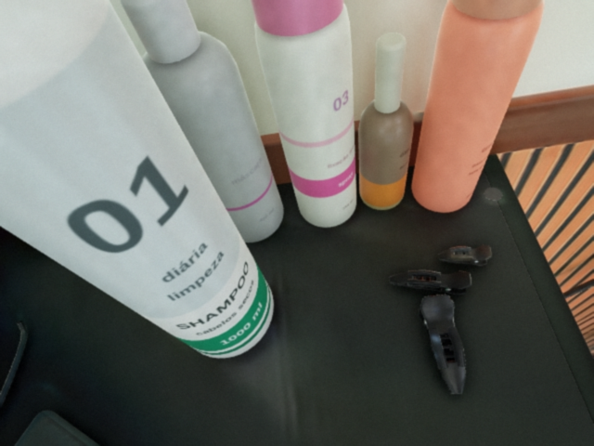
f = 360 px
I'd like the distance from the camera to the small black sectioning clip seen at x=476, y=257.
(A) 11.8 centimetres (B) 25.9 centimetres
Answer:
(B)
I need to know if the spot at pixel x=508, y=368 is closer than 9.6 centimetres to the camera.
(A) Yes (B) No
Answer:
(B)
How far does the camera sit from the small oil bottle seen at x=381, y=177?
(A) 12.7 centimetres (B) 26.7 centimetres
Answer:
(B)
